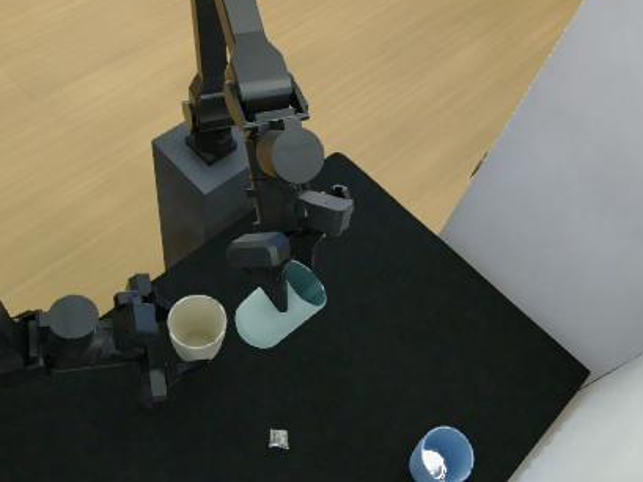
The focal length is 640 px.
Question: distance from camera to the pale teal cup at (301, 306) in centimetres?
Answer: 74.6 cm

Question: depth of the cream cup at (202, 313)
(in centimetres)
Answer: 92.0 cm

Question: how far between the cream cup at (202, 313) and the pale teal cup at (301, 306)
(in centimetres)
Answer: 22.9 cm

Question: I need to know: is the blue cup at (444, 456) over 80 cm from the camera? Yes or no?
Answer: yes

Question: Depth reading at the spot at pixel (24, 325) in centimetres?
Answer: 79.6 cm

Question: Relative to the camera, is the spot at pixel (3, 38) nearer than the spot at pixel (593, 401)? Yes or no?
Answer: no

